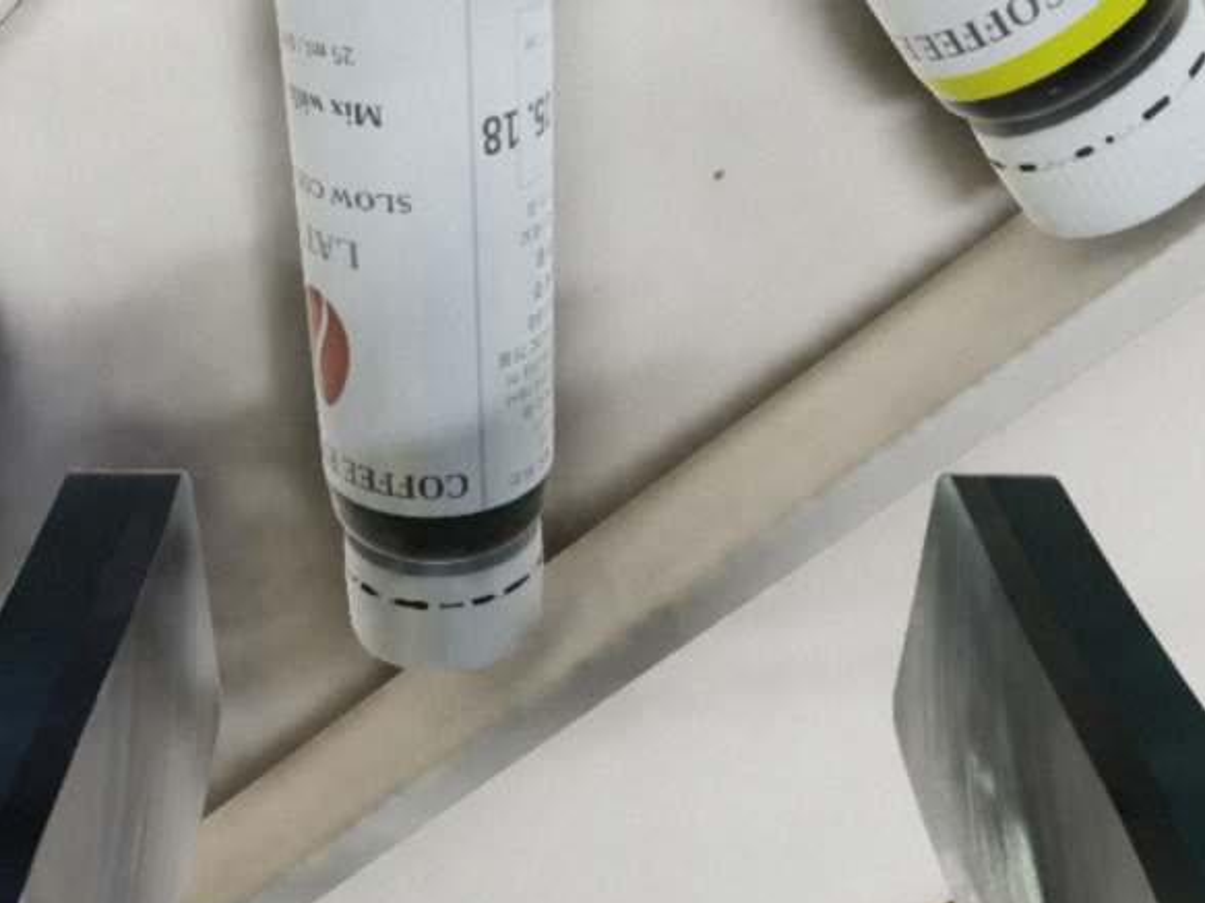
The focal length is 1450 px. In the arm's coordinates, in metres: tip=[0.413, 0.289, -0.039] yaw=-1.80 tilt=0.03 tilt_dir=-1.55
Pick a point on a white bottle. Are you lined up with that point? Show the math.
White bottle: pixel (470, 102)
Spot straight below the gripper: (529, 314)
Gap right in the image ≈ -0.006 m
Gap up in the image ≈ 0.020 m
Image right, in the arm's axes = (cos(yaw), sin(yaw)) = (cos(-1.80), sin(-1.80)) = (-0.227, -0.974)
Image up, in the arm's axes = (-sin(yaw), cos(yaw)) = (0.974, -0.227)
Move = gap right × image right + gap up × image up = -0.006 × (-0.227, -0.974) + 0.020 × (0.974, -0.227) = (0.021, 0.001) m
Goal = tip + move = (0.413, 0.289) + (0.021, 0.001) = (0.434, 0.290) m
Distance to move = √(0.021² + 0.001²) = 0.021 m
Lined up (within 0.02 m)? 0.021 ≥ 0.02, so no
